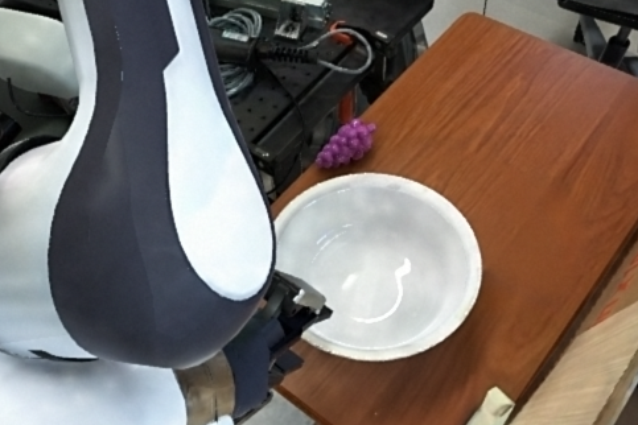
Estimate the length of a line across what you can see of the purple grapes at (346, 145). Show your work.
Real size ≈ 6.8 cm
Edges: (325, 167), (367, 125)
Size in the image = √((367 − 325)² + (167 − 125)²) = 59 px
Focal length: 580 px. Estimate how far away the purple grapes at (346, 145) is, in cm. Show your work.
Depth = focal length × real size ÷ size in the image = 580 × 6.8 ÷ 59 = 66.8 cm
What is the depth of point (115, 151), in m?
0.192
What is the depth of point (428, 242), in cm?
60.7
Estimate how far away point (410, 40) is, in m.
1.369
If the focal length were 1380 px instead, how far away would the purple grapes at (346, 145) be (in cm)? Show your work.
Depth = focal length × real size ÷ size in the image = 1380 × 6.8 ÷ 59 = 159.1 cm
